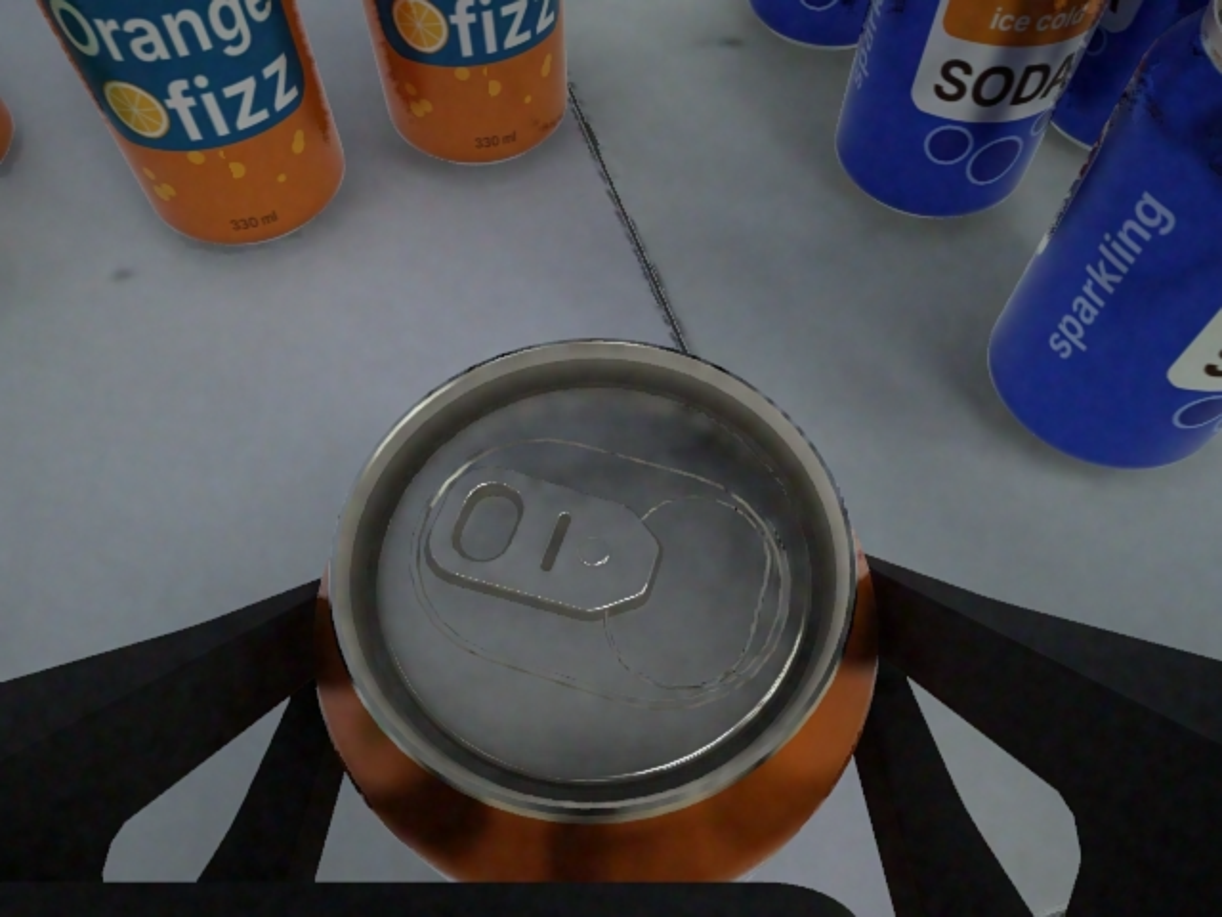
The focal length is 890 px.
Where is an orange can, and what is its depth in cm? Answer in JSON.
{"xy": [577, 688], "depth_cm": 8.7}
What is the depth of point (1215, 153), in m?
0.172
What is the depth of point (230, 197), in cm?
27.4
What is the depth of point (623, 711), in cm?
8.6
